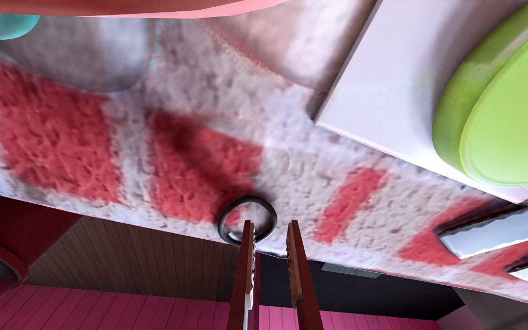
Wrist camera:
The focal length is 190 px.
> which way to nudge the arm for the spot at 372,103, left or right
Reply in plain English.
With respect to the fingers, the spot at 372,103 is located on the right.
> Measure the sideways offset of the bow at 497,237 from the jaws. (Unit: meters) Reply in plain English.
To be in line with the bow at 497,237, the fingertips should slide 0.169 meters right.
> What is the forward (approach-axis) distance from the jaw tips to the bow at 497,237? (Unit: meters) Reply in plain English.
Along the gripper's pointing direction, the bow at 497,237 lies ahead of the fingertips by 0.006 meters.
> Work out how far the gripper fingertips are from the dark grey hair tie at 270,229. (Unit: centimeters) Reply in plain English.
Distance from the claw tips to the dark grey hair tie at 270,229 is estimated at 1.2 centimeters.
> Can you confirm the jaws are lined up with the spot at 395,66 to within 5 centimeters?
No
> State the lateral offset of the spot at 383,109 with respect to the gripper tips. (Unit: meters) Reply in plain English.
Measured left/right from the fingertips, the spot at 383,109 sits 0.051 meters right.
